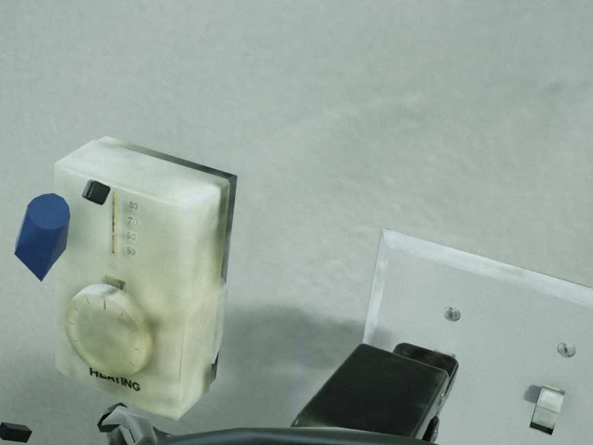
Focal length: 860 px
<question>What's the depth to the thermostat dial near (112,313)? Measure in inches.</question>
<answer>roughly 14.6 in</answer>
<question>Check: the light switch near (543,415) nearer than 23 in to camera?</question>
<answer>yes</answer>
<question>Between the light switch near (543,415) and the thermostat dial near (112,313), how far is it? Measure in inches.</question>
<answer>roughly 7.4 in</answer>
<question>Please compute the straight-line distance between pixel (264,176) and pixel (222,104). Measure in inches.</question>
<answer>roughly 1.4 in</answer>
